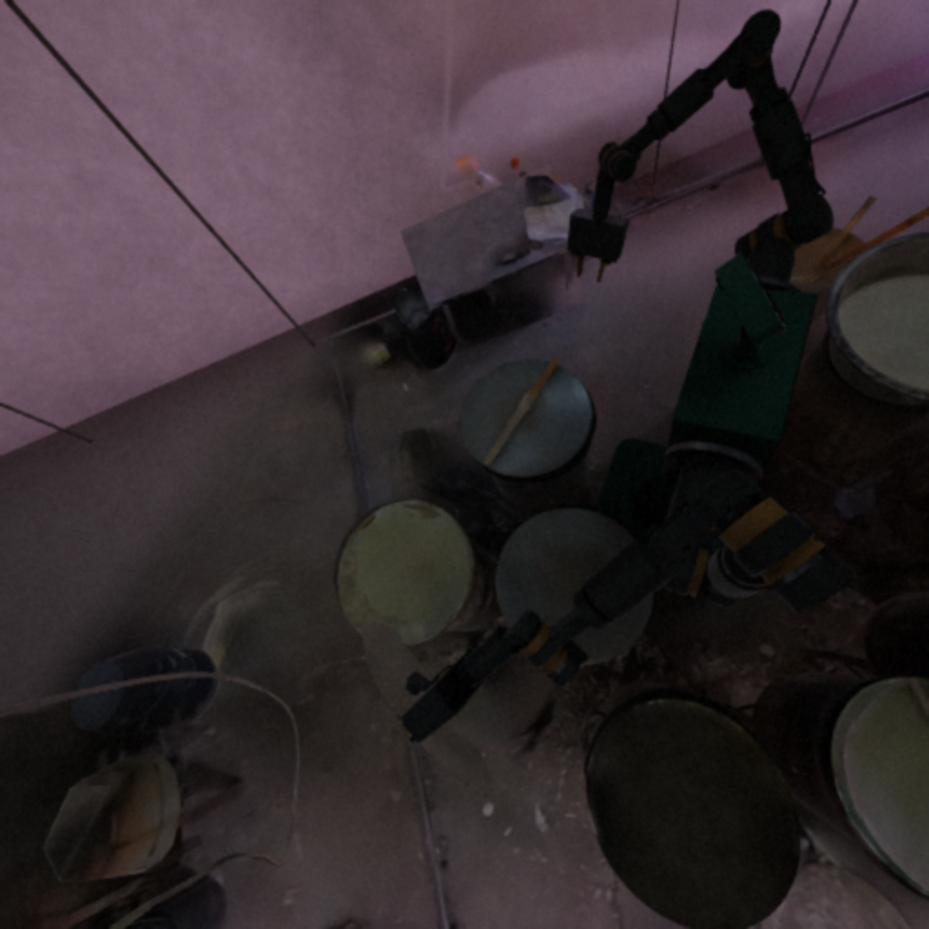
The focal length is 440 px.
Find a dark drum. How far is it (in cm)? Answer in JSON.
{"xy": [810, 715], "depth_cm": 104.8}
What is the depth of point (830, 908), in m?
1.349
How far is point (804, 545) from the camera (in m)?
0.429
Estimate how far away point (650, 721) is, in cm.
100.3
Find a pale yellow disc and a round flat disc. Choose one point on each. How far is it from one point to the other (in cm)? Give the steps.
Pale yellow disc: at (401, 545), depth ≈ 130.0 cm
Round flat disc: at (536, 452), depth ≈ 129.9 cm
Difference in the image plane ≈ 47.8 cm
Depth difference = 130.0 − 129.9 = 0.1 cm
Straight-line distance = √(difference in the image plane² + depth difference²) = √(47.8² + 0.1²) = 47.8 cm
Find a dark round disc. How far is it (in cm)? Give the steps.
Pixel: (677, 853)
Edge pixels: (606, 858), (779, 772)
Size in the image = √((779 − 606)² + (858 − 772)²) = 193 px
Actual size ≈ 40.7 cm
Distance = focal length × actual size ÷ size in the image = 440 × 40.7 ÷ 193 = 92.8 cm
